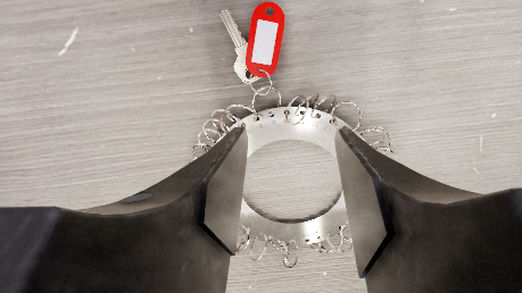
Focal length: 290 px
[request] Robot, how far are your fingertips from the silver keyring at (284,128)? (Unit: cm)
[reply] about 7.6 cm
